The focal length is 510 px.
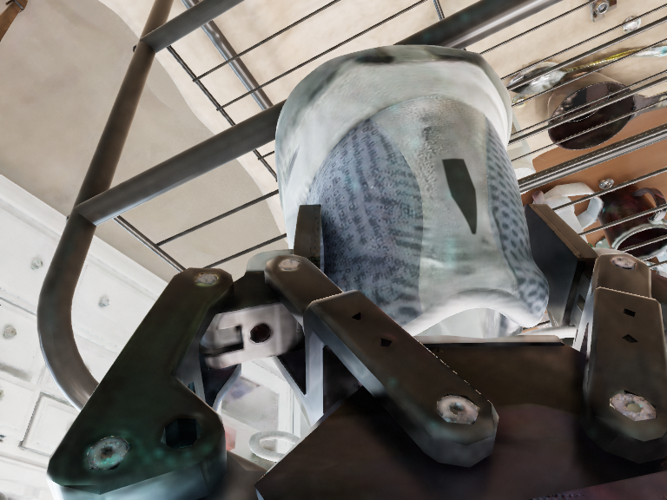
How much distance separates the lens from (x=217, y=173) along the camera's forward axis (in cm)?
166.2

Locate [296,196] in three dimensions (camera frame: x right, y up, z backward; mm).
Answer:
(-13, 20, -188)

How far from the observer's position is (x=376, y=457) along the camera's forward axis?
7.5 cm

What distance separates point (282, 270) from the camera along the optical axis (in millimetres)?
118

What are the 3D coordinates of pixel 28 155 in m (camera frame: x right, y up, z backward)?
(-0.939, 0.290, -1.582)

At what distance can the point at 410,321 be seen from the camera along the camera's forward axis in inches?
4.96

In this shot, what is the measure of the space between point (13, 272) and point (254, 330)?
1.718 m

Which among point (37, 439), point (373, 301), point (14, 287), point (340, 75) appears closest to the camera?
point (373, 301)

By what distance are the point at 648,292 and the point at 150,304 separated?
2.036 meters

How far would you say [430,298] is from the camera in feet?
0.409

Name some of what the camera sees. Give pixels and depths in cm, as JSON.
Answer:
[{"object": "black metal shoe rack", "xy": [70, 383], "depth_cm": 22.2}]

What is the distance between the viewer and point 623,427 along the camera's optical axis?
72 millimetres

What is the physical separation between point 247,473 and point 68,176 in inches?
70.93

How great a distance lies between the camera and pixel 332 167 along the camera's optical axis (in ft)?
0.519

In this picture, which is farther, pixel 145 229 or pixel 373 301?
pixel 145 229

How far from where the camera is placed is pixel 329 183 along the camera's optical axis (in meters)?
0.156

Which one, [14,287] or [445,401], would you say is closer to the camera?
[445,401]

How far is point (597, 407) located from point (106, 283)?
1.961 meters
